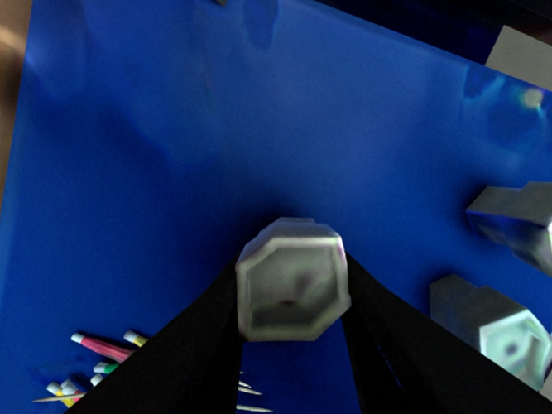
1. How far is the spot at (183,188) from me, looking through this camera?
16.2 cm.
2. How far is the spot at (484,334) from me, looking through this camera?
12.0 cm.
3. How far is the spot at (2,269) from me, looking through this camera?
17.5 cm.
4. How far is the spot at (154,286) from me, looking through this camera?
17.5 cm.
